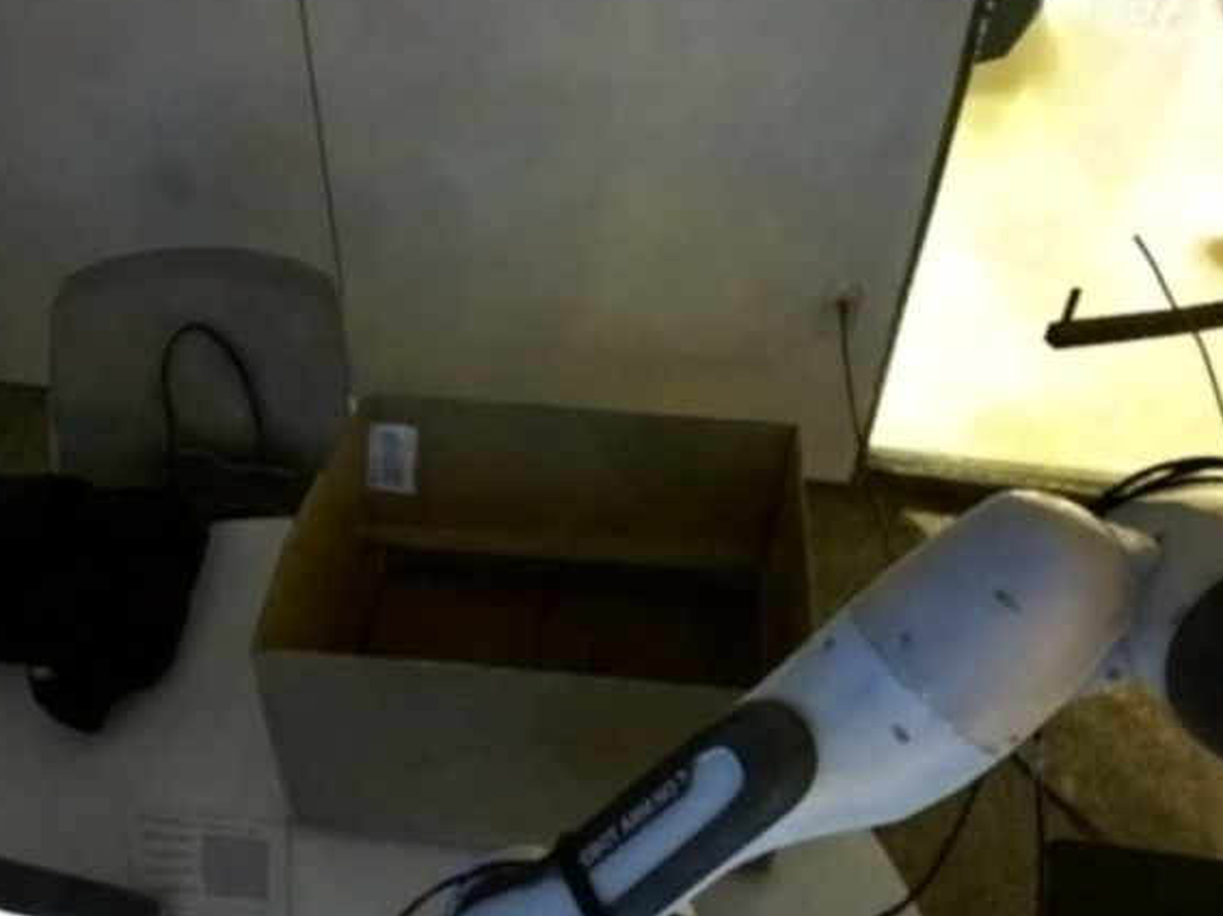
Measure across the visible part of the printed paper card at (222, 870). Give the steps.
Real size: about 14.4 cm
Endpoints: (134, 868), (284, 873)
Size in the image = sqrt((284 - 134)^2 + (873 - 868)^2) = 150 px
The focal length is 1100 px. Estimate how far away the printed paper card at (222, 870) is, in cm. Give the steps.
Distance = focal length * real size / size in the image = 1100 * 14.4 / 150 = 105.6 cm
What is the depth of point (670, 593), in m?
1.28
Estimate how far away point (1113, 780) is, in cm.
196.1
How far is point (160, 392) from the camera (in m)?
1.53
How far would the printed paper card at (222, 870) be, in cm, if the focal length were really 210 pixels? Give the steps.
Distance = focal length * real size / size in the image = 210 * 14.4 / 150 = 20.2 cm
